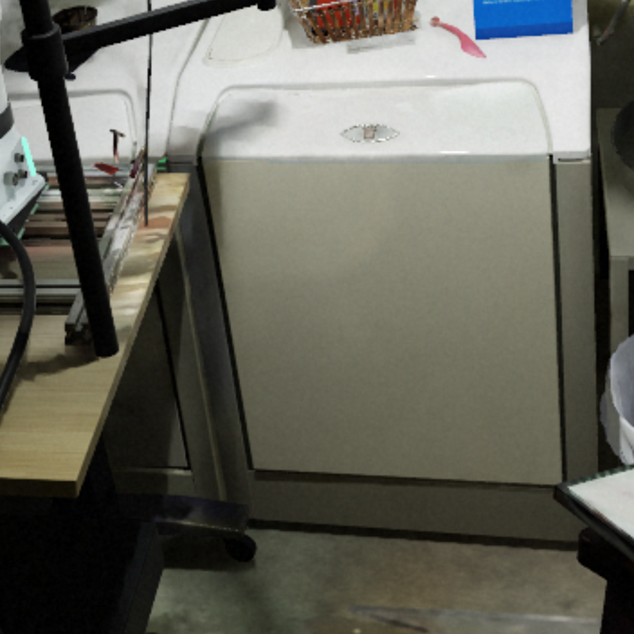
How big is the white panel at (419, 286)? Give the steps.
True size ≈ 55.6 cm
Edge pixels: (225, 294), (554, 282)
Size in pixels = √((554 − 225)² + (294 − 282)²) = 329 px
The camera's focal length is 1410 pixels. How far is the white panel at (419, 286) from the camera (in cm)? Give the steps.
Depth = focal length × true size ÷ size in pixels = 1410 × 55.6 ÷ 329 = 238.3 cm
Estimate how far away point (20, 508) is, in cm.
272.2
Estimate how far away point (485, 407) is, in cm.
246.4
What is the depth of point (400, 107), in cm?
231.7
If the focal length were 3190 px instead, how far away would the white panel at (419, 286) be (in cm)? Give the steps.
Depth = focal length × true size ÷ size in pixels = 3190 × 55.6 ÷ 329 = 539.1 cm
